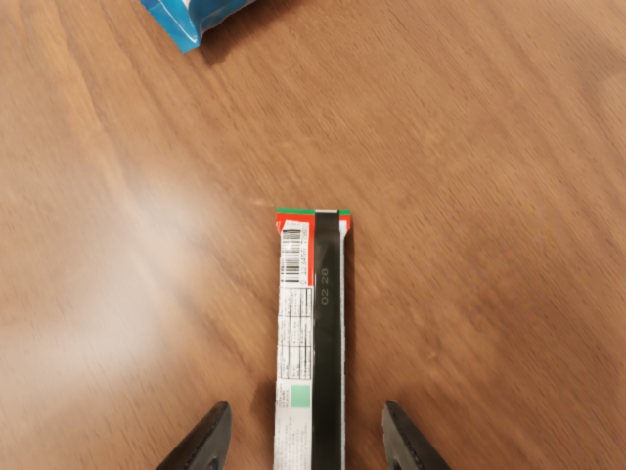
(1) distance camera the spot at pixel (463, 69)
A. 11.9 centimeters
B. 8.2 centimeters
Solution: A.
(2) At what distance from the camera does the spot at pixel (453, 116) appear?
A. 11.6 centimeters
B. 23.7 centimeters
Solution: A.
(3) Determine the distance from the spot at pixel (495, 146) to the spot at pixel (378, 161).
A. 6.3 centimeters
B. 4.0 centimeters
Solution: A.
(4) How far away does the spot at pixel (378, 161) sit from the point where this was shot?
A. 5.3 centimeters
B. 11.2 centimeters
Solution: B.
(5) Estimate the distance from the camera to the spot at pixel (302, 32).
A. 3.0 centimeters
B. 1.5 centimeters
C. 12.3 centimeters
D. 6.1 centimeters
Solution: C.
